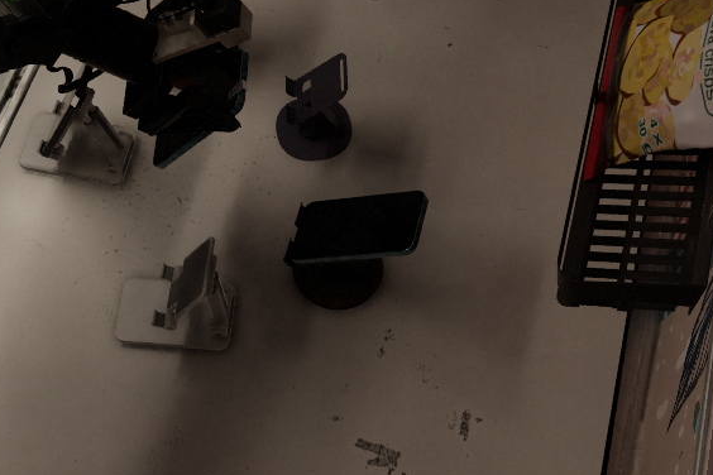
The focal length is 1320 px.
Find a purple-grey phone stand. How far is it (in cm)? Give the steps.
Pixel: (314, 128)
Endpoints: (309, 70), (315, 160)
Span in pixels = sqrt((315 - 309)**2 + (160 - 70)**2) = 90 px
True span ~ 10.2 cm
Depth = focal length * true span / span in pixels = 1320 * 10.2 / 90 = 149.6 cm
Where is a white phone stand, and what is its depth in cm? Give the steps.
Pixel: (195, 287)
Endpoints: (124, 286), (236, 295)
Span in pixels = sqrt((236 - 124)**2 + (295 - 286)**2) = 112 px
True span ~ 11.5 cm
Depth = focal length * true span / span in pixels = 1320 * 11.5 / 112 = 135.5 cm
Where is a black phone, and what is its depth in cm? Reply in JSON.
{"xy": [372, 226], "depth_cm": 129.4}
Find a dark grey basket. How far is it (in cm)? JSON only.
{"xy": [625, 300], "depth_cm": 99.7}
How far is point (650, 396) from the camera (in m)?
1.35
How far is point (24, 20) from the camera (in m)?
1.06
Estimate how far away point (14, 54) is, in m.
1.07
